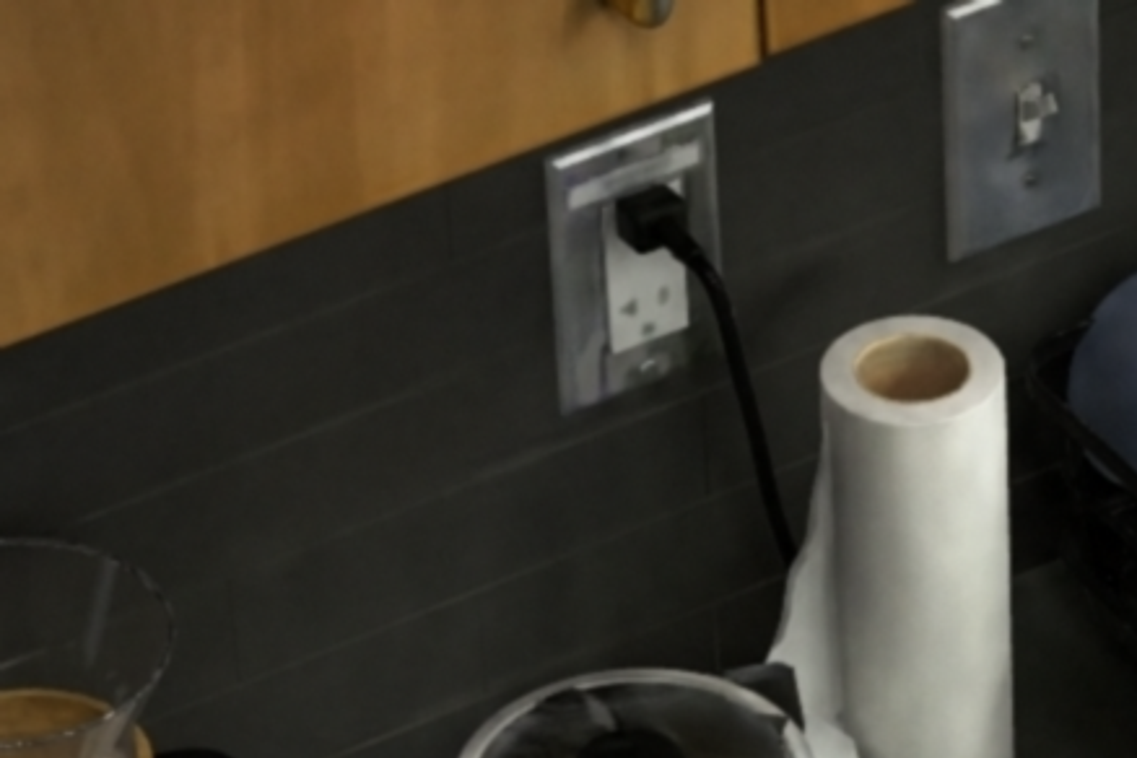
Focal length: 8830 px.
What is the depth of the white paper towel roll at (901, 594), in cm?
329.7
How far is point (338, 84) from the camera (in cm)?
264.3
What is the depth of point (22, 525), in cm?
306.6
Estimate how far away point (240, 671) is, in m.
3.161
